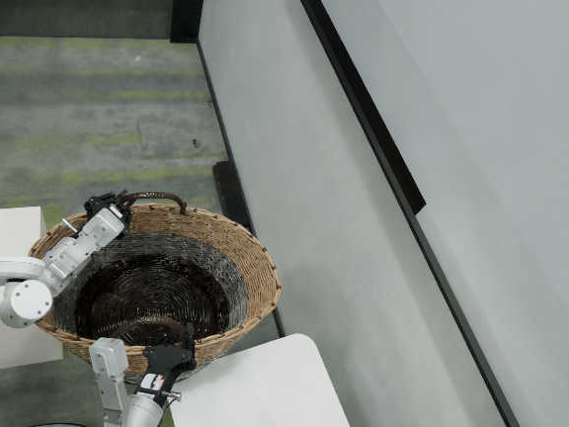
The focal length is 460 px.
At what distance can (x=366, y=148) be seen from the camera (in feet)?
3.774

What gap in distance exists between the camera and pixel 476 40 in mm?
801

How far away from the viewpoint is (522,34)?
72.3 cm

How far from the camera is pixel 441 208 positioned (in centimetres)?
92.0

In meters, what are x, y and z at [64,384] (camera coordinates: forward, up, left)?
(1.489, -0.566, 0.731)

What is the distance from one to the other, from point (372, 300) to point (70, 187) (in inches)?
53.38

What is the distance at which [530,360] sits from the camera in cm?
76.8

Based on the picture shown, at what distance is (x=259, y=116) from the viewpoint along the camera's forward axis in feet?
5.906

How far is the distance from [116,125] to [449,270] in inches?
67.70

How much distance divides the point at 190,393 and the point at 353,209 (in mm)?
611

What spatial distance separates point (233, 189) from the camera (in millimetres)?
2063

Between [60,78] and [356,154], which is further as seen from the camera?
[60,78]

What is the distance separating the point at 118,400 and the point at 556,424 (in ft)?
2.143

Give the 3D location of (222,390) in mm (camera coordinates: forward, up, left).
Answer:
(1077, -416, 146)

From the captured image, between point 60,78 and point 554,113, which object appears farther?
point 60,78

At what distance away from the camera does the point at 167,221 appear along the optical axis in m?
0.958

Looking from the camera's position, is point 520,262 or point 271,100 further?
point 271,100

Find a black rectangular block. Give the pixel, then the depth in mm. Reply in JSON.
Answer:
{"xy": [225, 183], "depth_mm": 2068}
